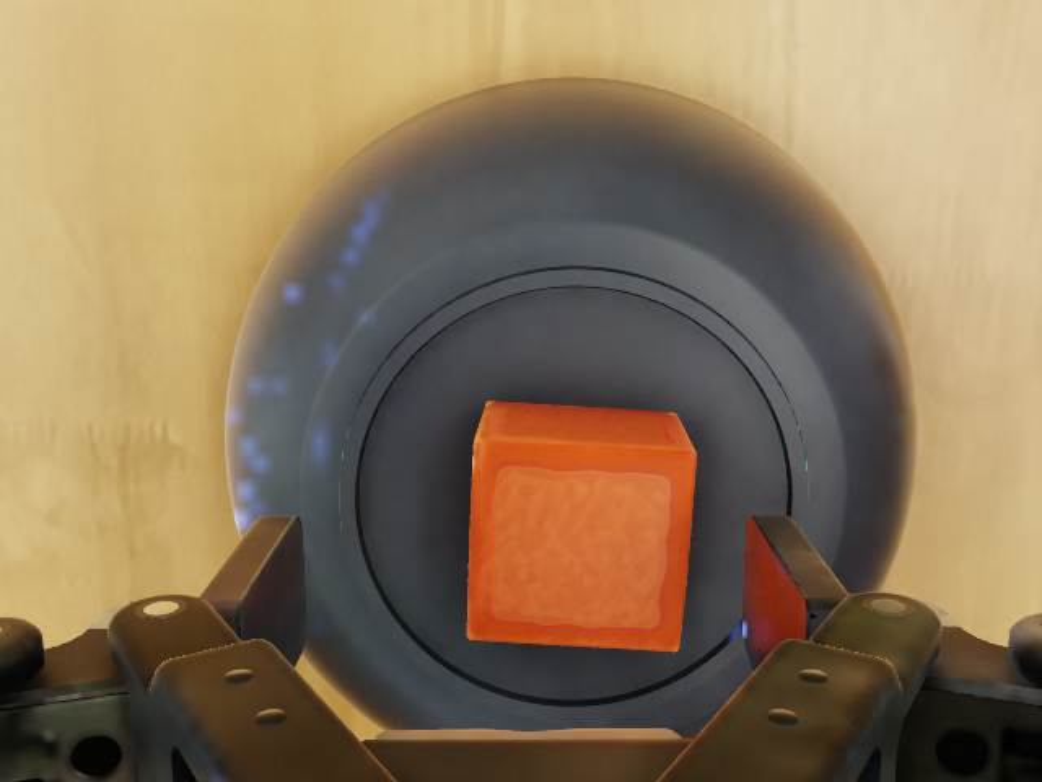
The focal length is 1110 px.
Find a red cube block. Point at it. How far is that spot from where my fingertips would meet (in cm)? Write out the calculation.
Where the fingertips would meet: pixel (522, 560), depth ≈ 18.2 cm
Red cube block: pixel (611, 546), depth ≈ 18.7 cm
Ahead = object depth - fingertip depth = 18.7 - 18.2 = 0.5 cm
Right of the fingertips ≈ 1.5 cm
Down from the fingertips ≈ -0.2 cm
Total distance = √(ahead² + right² + down²) = √(0.5² + 1.5² + (-0.2)²) = 1.6 cm
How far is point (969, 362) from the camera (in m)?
0.275
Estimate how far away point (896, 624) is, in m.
0.123
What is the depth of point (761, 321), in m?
0.209
